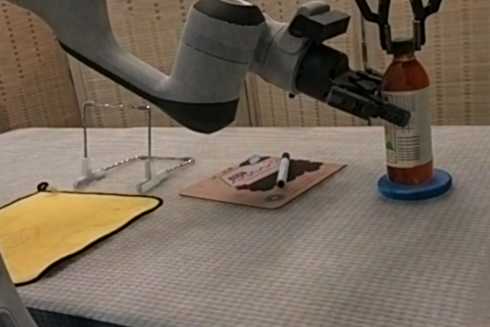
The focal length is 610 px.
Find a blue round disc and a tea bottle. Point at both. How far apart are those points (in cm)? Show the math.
Blue round disc: pixel (405, 192), depth ≈ 81.4 cm
Tea bottle: pixel (405, 69), depth ≈ 77.7 cm
Difference across the image ≈ 15.6 cm
Depth difference = 81.4 - 77.7 = 3.7 cm
Total distance = √(difference across the image² + depth difference²) = √(15.6² + 3.7²) = 16.0 cm
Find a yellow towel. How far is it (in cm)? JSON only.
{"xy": [45, 224], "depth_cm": 90.0}
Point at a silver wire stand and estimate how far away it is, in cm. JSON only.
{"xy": [153, 178], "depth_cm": 101.3}
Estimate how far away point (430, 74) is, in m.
1.37
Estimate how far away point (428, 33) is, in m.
1.34
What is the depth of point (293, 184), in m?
0.93
